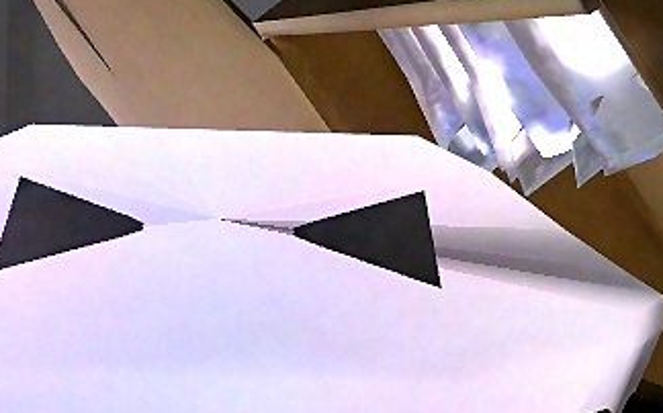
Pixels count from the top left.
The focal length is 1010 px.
the surface at <561, 52> distance from the surface at <297, 115> (centimeters) ... 15
greater camera distance (the surface at <561, 52>, the surface at <189, 197>) ... surface at <561, 52>
Euclidean distance the surface at <279, 62> to the surface at <189, 197> (centimeters) ... 37
the surface at <363, 362> observed depth (centimeters) ... 7
the surface at <279, 62> camera depth (centimeters) ... 44
viewer distance to the surface at <297, 115> (centimeters) ... 46
the surface at <565, 391> camera depth (centimeters) ... 8
the surface at <234, 221> depth estimate (centimeters) ... 7
